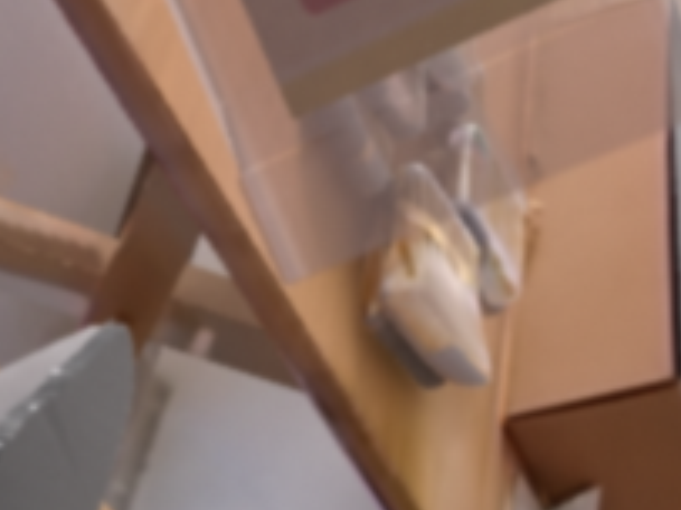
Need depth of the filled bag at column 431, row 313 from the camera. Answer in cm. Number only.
58.7
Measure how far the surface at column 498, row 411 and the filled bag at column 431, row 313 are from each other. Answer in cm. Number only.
15.1
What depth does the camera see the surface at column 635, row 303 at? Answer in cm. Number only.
73.8
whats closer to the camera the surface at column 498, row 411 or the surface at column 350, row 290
surface at column 350, row 290
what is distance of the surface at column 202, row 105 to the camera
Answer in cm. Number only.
51.8
